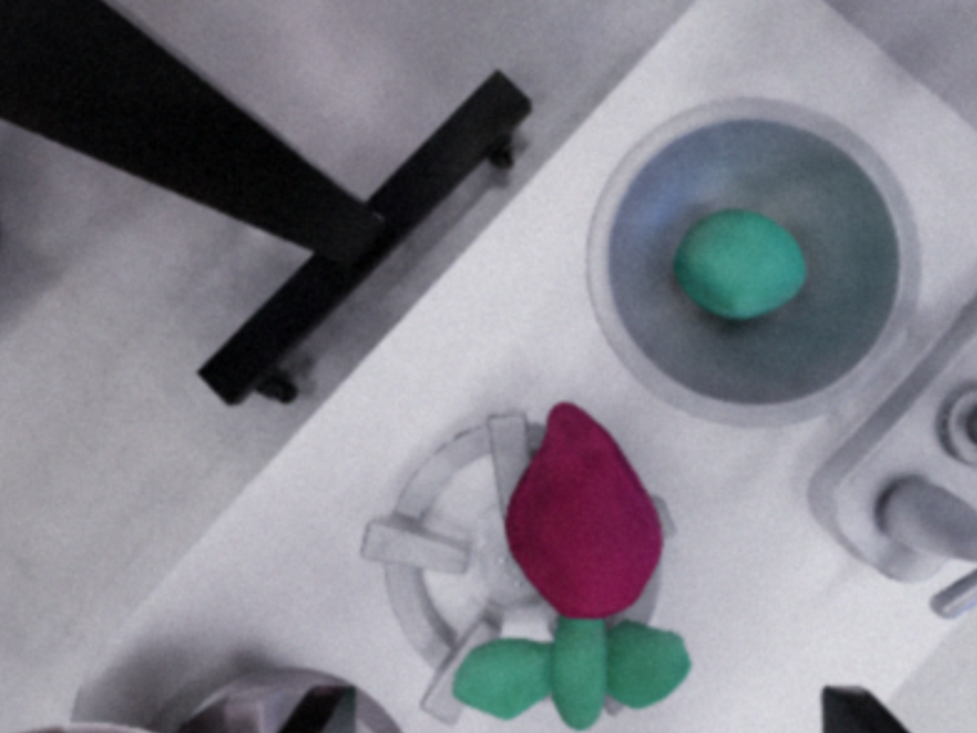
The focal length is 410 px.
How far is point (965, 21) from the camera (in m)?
0.176
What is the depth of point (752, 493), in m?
0.200
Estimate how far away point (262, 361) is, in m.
0.567
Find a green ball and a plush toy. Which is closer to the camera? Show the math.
Green ball: at (742, 284), depth ≈ 20.7 cm
Plush toy: at (563, 525), depth ≈ 13.9 cm
Comparison: 13.9 < 20.7
Answer: plush toy
